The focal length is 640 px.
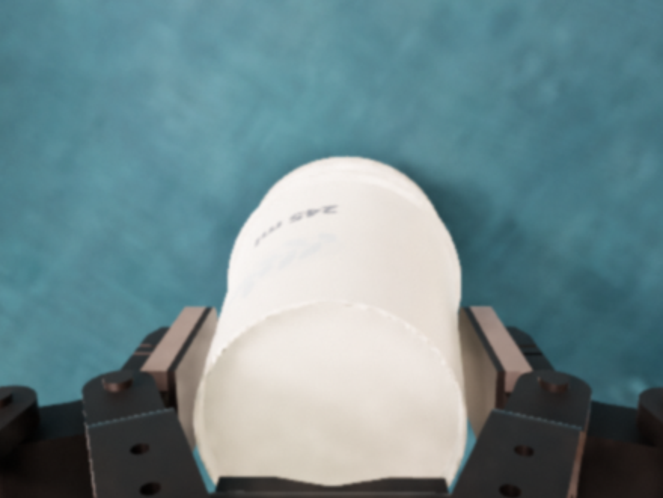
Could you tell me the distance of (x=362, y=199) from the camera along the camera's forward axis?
178 mm

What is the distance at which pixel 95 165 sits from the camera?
0.24m

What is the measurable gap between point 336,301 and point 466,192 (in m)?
0.13

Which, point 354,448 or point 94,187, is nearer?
point 354,448

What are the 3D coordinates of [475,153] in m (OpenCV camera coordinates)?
(0.053, -0.035, 0.236)

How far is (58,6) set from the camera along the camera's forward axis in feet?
0.74

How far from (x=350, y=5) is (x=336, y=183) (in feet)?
0.24

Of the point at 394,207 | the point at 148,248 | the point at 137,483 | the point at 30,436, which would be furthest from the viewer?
the point at 148,248

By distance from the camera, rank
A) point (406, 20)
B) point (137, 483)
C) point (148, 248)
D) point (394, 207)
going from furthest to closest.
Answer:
point (148, 248), point (406, 20), point (394, 207), point (137, 483)

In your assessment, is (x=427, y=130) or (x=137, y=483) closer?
(x=137, y=483)

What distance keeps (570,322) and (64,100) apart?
0.686 feet

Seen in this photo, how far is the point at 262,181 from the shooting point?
0.24 meters

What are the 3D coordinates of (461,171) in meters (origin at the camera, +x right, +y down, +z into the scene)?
(0.048, -0.029, 0.238)

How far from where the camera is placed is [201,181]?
0.24m

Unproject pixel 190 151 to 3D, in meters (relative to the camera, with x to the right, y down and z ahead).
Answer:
(-0.052, -0.036, 0.239)

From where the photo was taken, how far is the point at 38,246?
250 mm

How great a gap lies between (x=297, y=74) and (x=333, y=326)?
0.13 m

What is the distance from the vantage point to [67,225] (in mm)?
247

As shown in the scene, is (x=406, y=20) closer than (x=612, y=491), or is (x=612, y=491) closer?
(x=612, y=491)

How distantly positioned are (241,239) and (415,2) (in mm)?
103

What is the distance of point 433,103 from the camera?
232 millimetres

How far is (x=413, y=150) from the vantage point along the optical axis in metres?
0.24

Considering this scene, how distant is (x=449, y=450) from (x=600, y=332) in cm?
14.8
